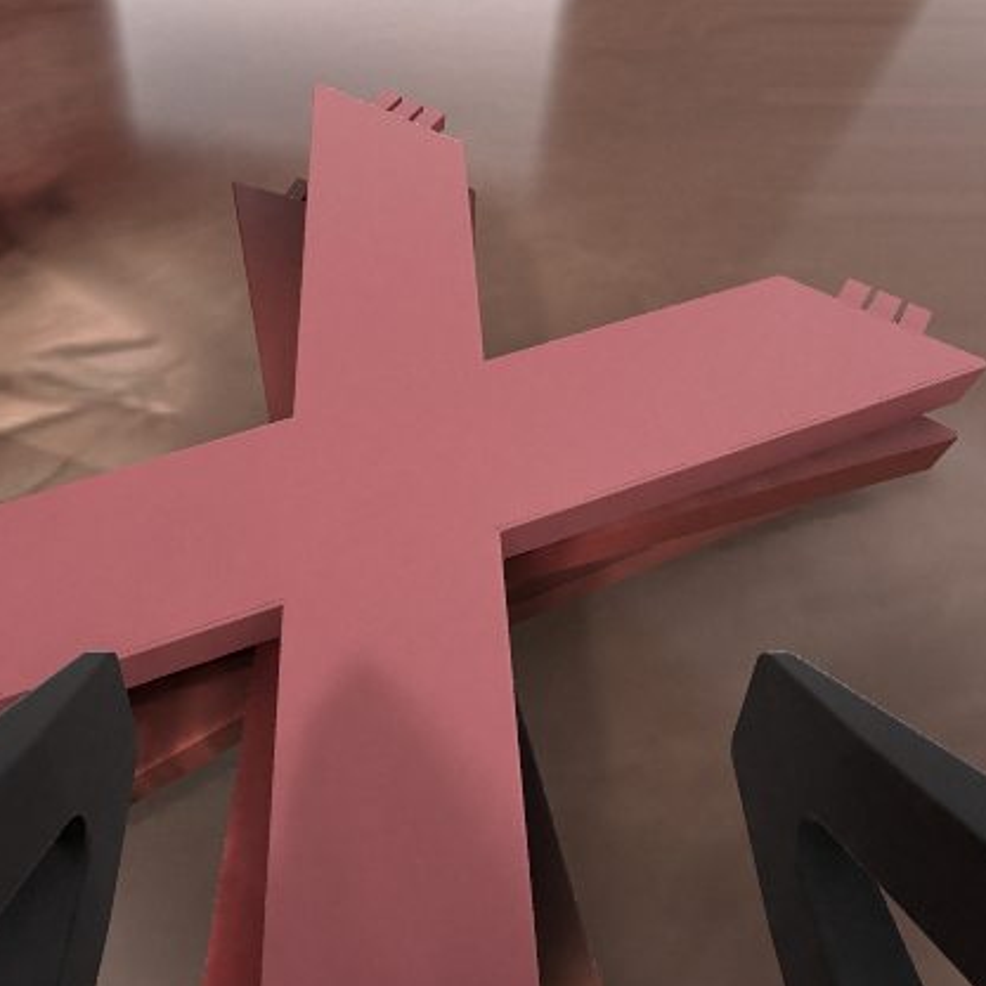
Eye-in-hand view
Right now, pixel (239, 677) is 7 cm from the gripper tips.
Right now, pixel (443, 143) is 15 cm from the gripper tips.
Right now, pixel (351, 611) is 5 cm from the gripper tips.
